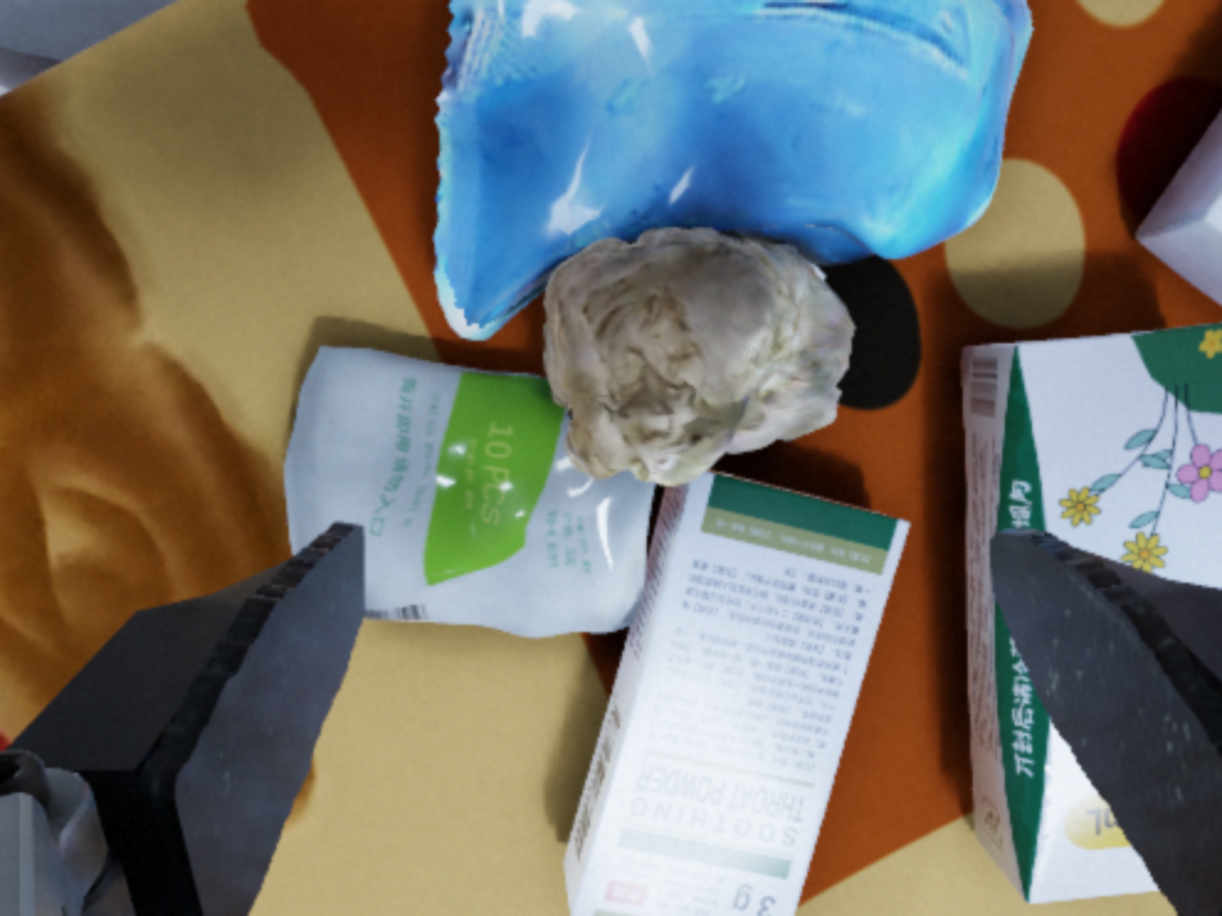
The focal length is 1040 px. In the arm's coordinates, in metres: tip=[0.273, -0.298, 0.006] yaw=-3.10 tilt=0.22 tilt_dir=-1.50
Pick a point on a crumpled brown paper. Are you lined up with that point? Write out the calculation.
Crumpled brown paper: at (657, 351)
Going straight down, the gripper lands at: (663, 475)
Gap right in the picture ≈ -0.001 m
Gap up in the picture ≈ 0.024 m
Picture right, in the arm's axes = (cos(yaw), sin(yaw)) = (cos(-3.10), sin(-3.10)) = (-0.999, -0.042)
Picture up, in the arm's axes = (-sin(yaw), cos(yaw)) = (0.042, -0.999)
Move = gap right · picture right + gap up · picture up = -0.001 · (-0.999, -0.042) + 0.024 · (0.042, -0.999) = (0.002, -0.024) m
New position = tip + move = (0.273, -0.298) + (0.002, -0.024) = (0.275, -0.322) m
Distance to move = √(0.002² + (-0.024)²) = 0.024 m
Lined up (within 0.02 m)? 0.024 ≥ 0.02, so no
